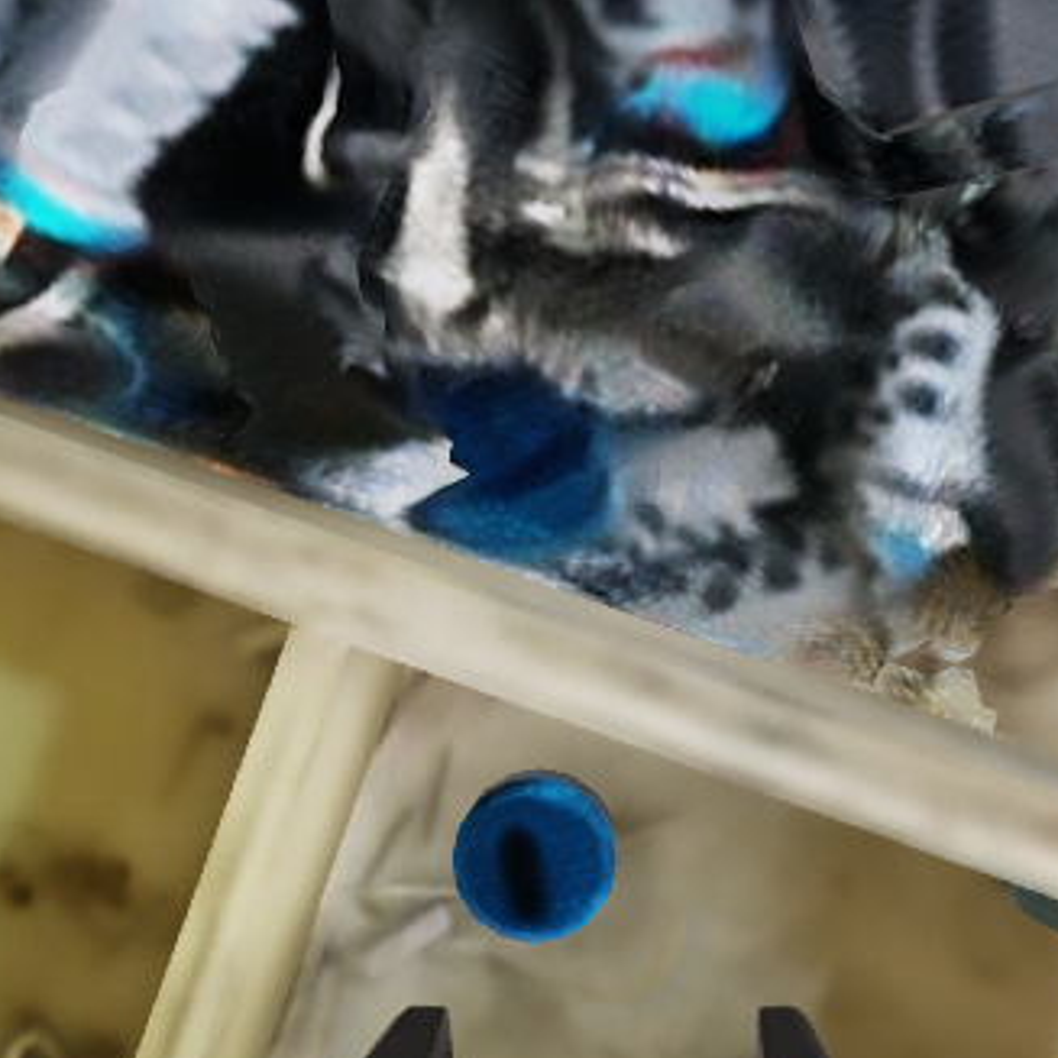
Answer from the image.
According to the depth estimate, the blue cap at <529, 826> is 14 centimeters from the camera.
